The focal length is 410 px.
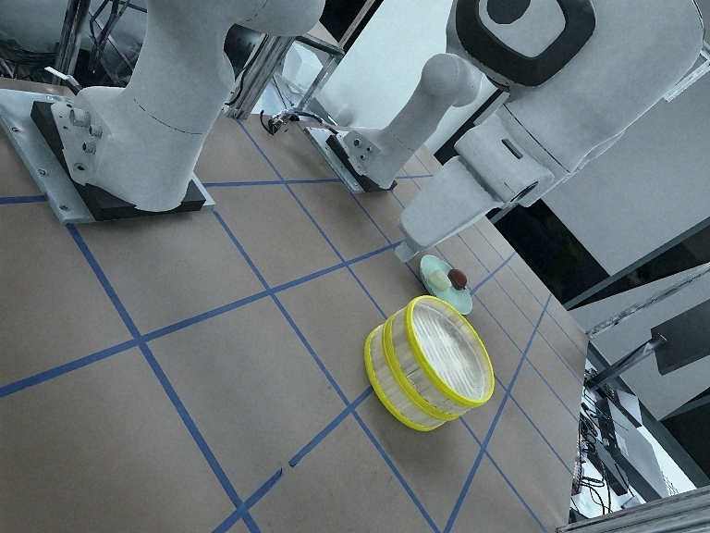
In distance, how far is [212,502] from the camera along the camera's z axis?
457mm

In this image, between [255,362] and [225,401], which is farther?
[255,362]

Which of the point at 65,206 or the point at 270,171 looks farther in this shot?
the point at 270,171

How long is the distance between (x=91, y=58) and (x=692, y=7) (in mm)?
1599

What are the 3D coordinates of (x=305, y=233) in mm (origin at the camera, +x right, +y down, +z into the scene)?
(-108, -72, 891)

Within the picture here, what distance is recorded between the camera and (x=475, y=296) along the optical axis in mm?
1270

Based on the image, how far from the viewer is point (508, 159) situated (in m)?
0.32

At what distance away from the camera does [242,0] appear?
0.43 meters

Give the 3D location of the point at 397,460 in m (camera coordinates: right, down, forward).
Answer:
(0.070, 0.317, 0.667)

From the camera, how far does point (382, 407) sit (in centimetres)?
71.7

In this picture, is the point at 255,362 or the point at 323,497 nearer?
the point at 323,497

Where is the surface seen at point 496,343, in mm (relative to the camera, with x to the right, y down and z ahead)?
(405, 221, 1164)

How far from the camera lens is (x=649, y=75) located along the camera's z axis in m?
0.29

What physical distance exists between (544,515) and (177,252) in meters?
0.87

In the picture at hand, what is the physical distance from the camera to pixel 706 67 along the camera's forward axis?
1.40 metres

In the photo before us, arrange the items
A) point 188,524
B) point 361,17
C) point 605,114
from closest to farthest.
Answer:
point 605,114, point 188,524, point 361,17

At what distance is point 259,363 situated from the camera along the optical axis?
2.000 ft

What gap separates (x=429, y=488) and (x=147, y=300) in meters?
0.53

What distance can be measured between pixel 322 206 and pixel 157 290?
0.51 metres

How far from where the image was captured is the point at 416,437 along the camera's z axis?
727mm

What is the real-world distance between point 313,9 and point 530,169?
0.36 meters

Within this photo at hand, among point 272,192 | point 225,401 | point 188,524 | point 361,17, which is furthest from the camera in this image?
point 361,17

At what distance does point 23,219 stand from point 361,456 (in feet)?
1.85
